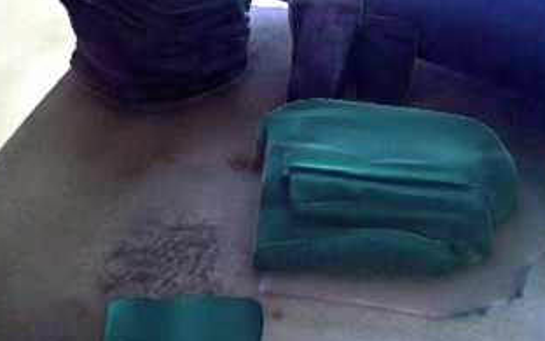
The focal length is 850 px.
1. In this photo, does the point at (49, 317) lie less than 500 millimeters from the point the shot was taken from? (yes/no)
No
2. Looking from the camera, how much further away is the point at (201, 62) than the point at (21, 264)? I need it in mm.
223
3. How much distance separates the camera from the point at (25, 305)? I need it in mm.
851
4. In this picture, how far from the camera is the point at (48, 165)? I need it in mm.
1052
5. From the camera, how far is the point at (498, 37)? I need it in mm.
1009
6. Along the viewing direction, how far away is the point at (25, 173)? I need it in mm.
1039
